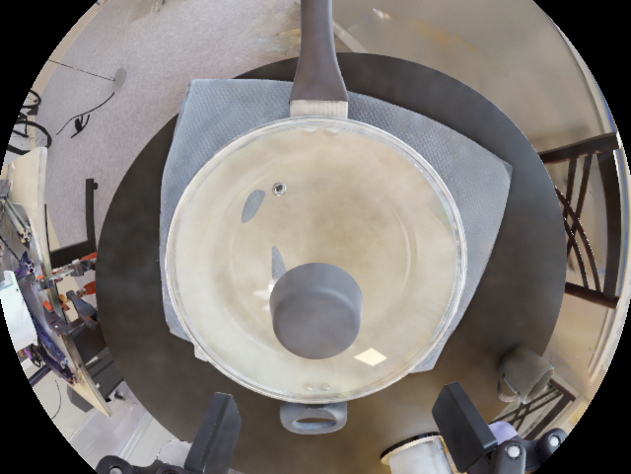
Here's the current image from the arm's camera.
<question>What depth would a depth sensor at the camera report for the gray mug located at (523, 360)?</question>
<answer>23.7 cm</answer>
<question>What's the straight distance from the silver paper towel holder located at (411, 441) over to point (270, 428)?</question>
<answer>31.6 cm</answer>
<question>Does the clear pan lid located at (310, 315) lie farther from the camera than point (270, 428)? Write 1 for yes and 0 for no.</question>
<answer>0</answer>
<question>Work out how much farther the silver paper towel holder located at (411, 441) lies from the camera than the chair located at (546, 154) does.</question>
<answer>5.2 cm</answer>
<question>Please estimate how far the clear pan lid located at (310, 315) lies from the gray mug located at (523, 360).</question>
<answer>45.4 cm</answer>
<question>How far is point (411, 449) to the chair located at (546, 154)?</question>
<answer>71.4 cm</answer>
